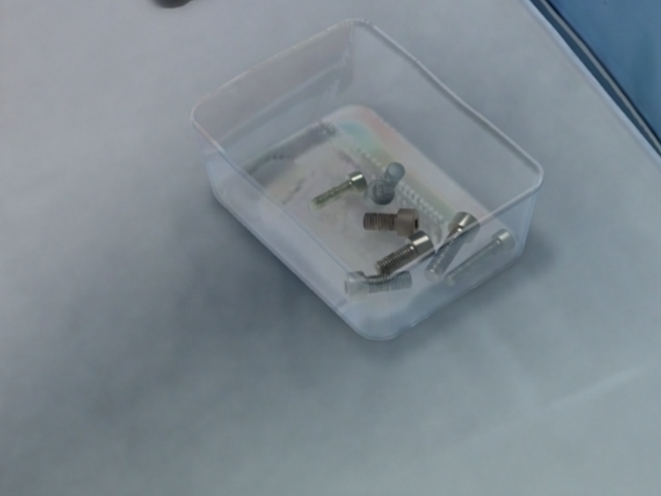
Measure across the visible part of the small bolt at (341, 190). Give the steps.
Real size ≈ 2.8 cm
Endpoints: (311, 208), (364, 178)
Apparent size = √((364 − 311)² + (208 − 178)²) = 61 px
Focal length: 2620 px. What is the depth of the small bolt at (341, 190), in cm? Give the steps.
Depth = focal length × real size / apparent size = 2620 × 2.8 / 61 = 120.3 cm
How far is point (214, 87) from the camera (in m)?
1.243
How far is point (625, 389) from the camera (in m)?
1.113
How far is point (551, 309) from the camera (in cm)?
114.5
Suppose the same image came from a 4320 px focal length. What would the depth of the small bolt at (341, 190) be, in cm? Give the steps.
Depth = focal length × real size / apparent size = 4320 × 2.8 / 61 = 198.3 cm
